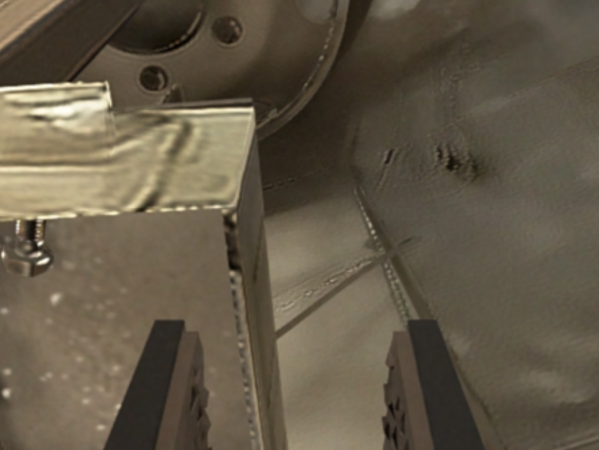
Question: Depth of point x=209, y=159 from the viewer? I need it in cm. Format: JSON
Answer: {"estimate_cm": 21.8}

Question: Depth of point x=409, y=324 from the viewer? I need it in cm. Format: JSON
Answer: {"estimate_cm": 10.4}

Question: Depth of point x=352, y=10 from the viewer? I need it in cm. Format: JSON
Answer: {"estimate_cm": 113.1}

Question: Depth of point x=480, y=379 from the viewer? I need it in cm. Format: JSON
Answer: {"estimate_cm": 76.7}

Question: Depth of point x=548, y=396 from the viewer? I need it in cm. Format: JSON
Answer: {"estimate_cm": 70.6}

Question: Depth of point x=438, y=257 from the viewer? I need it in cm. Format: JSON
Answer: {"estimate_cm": 98.3}

